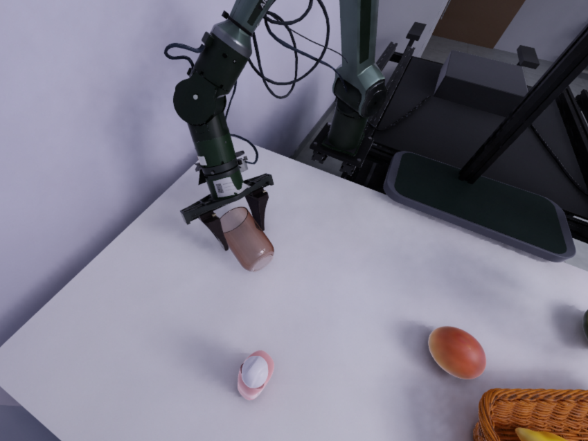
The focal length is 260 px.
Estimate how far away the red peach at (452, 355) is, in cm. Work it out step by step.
Real size ~ 6.1 cm
Edge pixels: (441, 367), (472, 336)
Apparent size = sqrt((472 - 441)**2 + (367 - 336)**2) = 44 px
Distance from the camera = focal length * real size / apparent size = 260 * 6.1 / 44 = 36.0 cm
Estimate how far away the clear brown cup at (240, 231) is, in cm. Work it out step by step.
Real size ~ 11.5 cm
Edge pixels: (226, 212), (265, 267)
Apparent size = sqrt((265 - 226)**2 + (267 - 212)**2) = 67 px
Distance from the camera = focal length * real size / apparent size = 260 * 11.5 / 67 = 44.6 cm
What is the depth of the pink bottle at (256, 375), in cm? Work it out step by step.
Real size ~ 3.3 cm
Edge pixels: (241, 365), (267, 383)
Apparent size = sqrt((267 - 241)**2 + (383 - 365)**2) = 32 px
Distance from the camera = focal length * real size / apparent size = 260 * 3.3 / 32 = 26.8 cm
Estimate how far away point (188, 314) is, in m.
0.41
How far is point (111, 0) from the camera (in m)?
0.40
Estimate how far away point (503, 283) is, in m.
0.47
